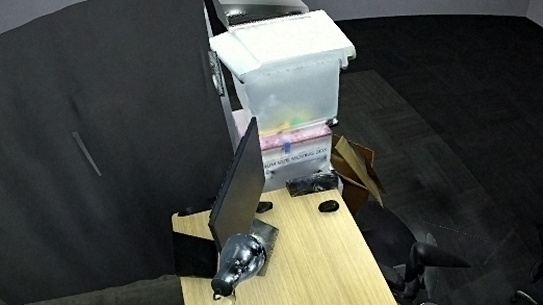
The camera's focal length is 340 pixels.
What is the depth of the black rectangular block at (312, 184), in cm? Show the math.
Physical span ≈ 25.2 cm
Edge pixels: (287, 190), (339, 178)
Apparent span = √((339 − 287)² + (190 − 178)²) = 53 px
Depth = focal length × physical span / apparent span = 340 × 25.2 / 53 = 161.7 cm
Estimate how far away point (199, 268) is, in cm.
131.7
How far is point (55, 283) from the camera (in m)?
1.897
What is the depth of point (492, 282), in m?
1.897
